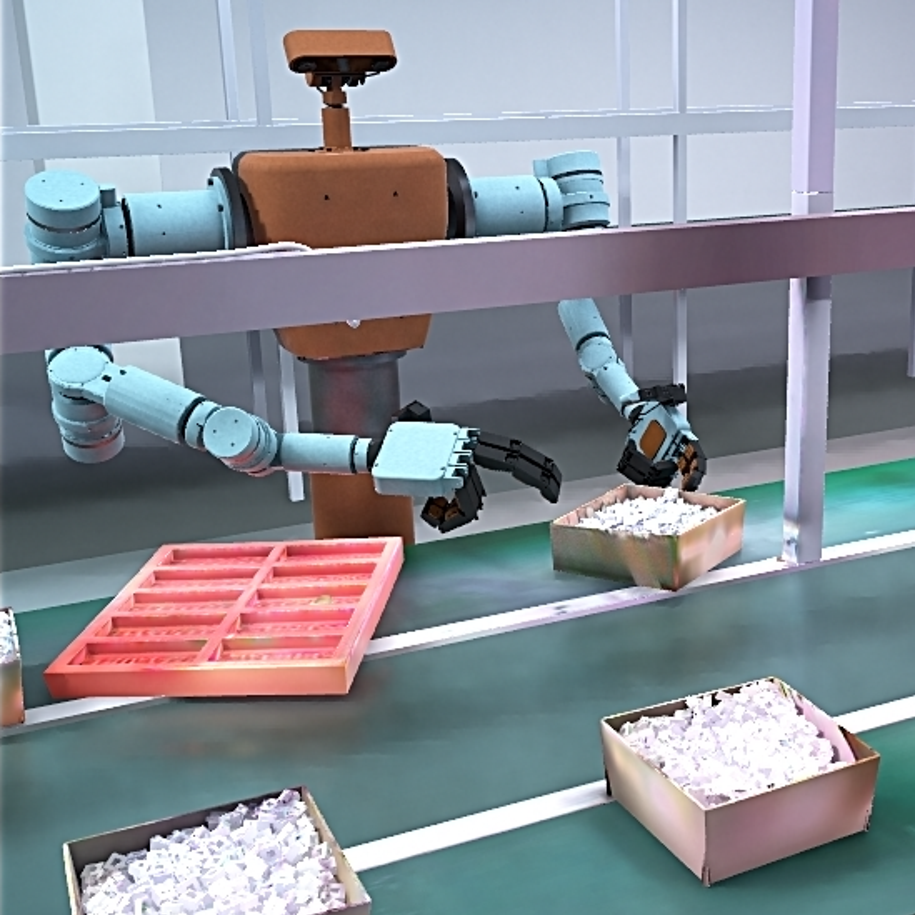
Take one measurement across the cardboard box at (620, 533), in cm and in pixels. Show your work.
Real size ≈ 28.8 cm
Edge pixels: (550, 524), (741, 549)
Size in pixels = sqrt((741 - 550)^2 + (549 - 524)^2) = 193 px
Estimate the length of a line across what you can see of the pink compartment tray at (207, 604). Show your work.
Real size ≈ 35.4 cm
Edge pixels: (90, 624), (381, 614)
Size in pixels = sqrt((381 - 90)^2 + (624 - 614)^2) = 291 px
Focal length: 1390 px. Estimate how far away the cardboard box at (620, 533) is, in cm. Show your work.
Depth = focal length * real size / size in pixels = 1390 * 28.8 / 193 = 207.4 cm
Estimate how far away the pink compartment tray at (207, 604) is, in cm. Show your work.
Depth = focal length * real size / size in pixels = 1390 * 35.4 / 291 = 169.1 cm
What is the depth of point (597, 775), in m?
1.419
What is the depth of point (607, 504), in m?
2.070
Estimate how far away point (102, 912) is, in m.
1.054
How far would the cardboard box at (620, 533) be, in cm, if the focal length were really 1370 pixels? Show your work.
Depth = focal length * real size / size in pixels = 1370 * 28.8 / 193 = 204.4 cm
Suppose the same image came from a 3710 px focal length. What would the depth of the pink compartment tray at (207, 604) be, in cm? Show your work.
Depth = focal length * real size / size in pixels = 3710 * 35.4 / 291 = 451.3 cm
